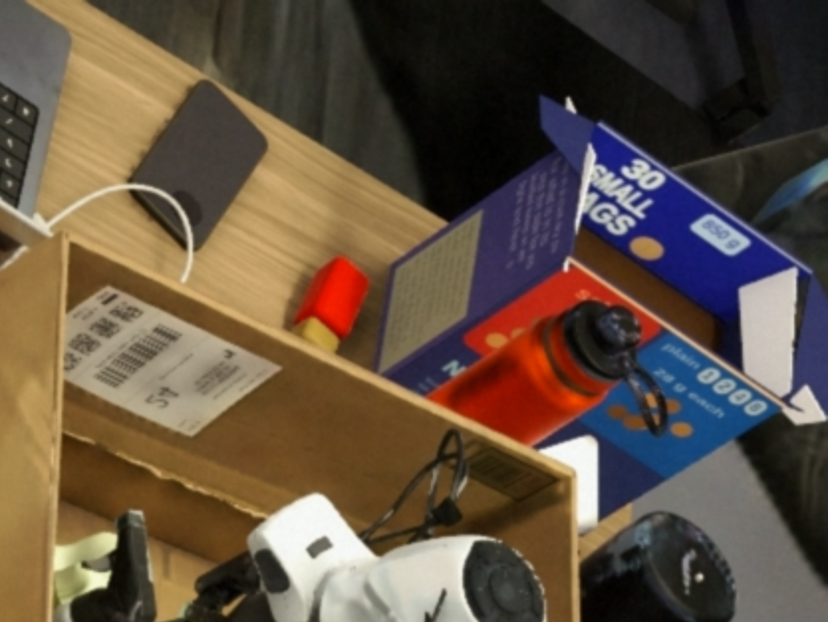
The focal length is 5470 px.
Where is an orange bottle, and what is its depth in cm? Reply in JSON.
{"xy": [523, 370], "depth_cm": 395.7}
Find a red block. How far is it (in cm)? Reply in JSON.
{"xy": [334, 289], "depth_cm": 412.4}
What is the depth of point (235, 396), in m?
3.75
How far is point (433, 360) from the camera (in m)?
4.12
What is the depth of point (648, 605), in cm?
401.2
